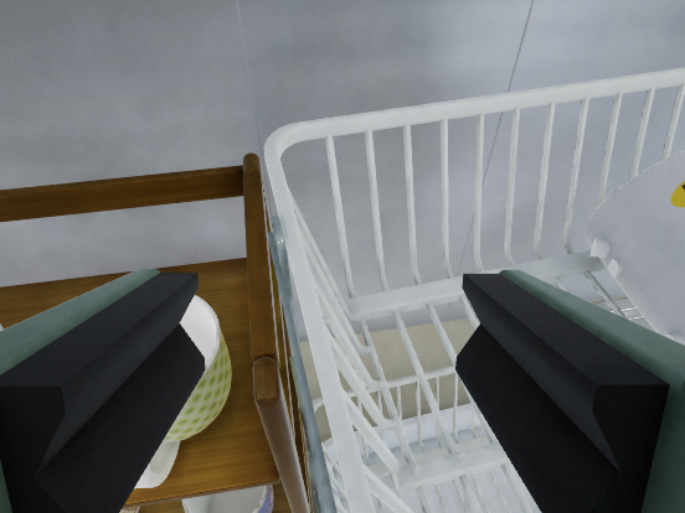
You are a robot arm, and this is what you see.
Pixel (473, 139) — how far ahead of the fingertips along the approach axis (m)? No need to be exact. Pixel (473, 139): 0.39 m.
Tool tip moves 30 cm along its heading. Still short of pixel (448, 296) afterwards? No.
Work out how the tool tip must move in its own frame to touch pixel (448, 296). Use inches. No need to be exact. You'd move 3 in to the right, 2 in down and 7 in forward.
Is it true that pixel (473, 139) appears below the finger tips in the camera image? No.
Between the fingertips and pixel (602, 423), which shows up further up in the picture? The fingertips are further up in the picture.
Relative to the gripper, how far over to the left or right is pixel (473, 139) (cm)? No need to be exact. 14 cm to the right or so.
